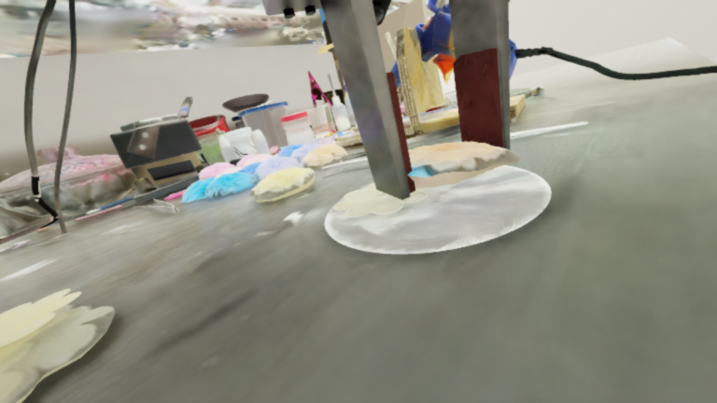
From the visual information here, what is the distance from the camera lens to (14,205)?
35.9 cm

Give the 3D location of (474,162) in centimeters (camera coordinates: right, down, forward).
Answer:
(4.1, -1.4, 9.0)

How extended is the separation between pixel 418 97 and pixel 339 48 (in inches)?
8.62

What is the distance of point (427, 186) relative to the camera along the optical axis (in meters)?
0.095

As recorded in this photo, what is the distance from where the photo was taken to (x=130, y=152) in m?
0.333

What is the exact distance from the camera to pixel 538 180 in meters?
0.106

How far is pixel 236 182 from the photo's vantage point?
25.9cm

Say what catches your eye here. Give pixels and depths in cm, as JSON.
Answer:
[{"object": "peach fabric flower", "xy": [436, 158], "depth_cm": 9.6}, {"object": "cord", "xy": [60, 155], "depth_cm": 23.9}, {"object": "small box", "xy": [177, 167], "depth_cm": 36.5}]

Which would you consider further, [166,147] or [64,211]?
[64,211]

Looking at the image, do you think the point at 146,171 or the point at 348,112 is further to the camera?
the point at 348,112

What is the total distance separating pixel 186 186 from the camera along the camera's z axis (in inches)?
13.89

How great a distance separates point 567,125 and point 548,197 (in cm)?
12.4

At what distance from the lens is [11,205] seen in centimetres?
35.9

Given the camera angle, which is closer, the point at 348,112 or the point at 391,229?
the point at 391,229

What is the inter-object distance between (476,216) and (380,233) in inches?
1.36

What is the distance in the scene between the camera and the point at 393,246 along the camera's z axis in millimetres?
87

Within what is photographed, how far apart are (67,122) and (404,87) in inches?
12.54

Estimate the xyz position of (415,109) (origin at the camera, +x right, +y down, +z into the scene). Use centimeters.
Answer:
(6.2, -10.0, 28.0)
